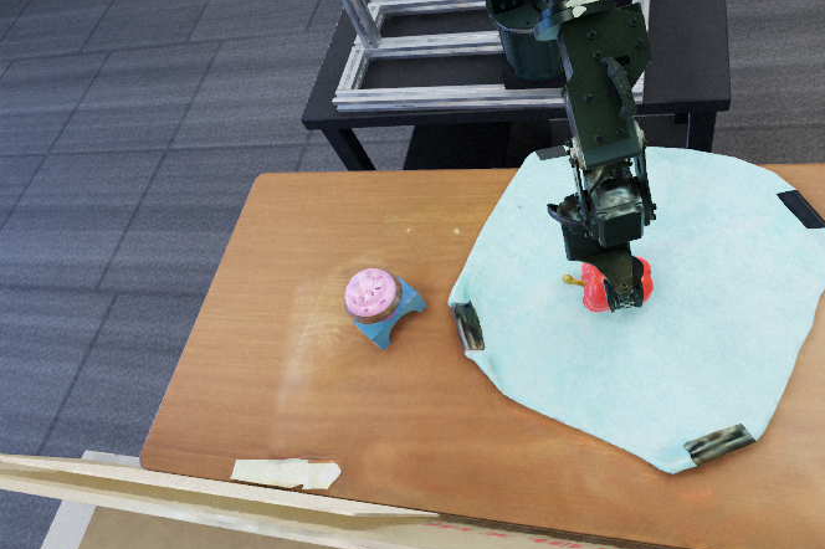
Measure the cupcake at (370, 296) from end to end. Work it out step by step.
Real span ≈ 4.9 cm
Edge pixels: (345, 296), (402, 296)
Span in pixels = 402 - 345 = 57 px
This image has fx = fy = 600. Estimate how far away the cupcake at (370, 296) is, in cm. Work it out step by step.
Distance from the camera = focal length * real span / span in pixels = 600 * 4.9 / 57 = 51.6 cm
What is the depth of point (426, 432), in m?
0.513
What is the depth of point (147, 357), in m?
1.509
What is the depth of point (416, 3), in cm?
81.6
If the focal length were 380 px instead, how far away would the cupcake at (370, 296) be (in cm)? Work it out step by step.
Distance from the camera = focal length * real span / span in pixels = 380 * 4.9 / 57 = 32.7 cm
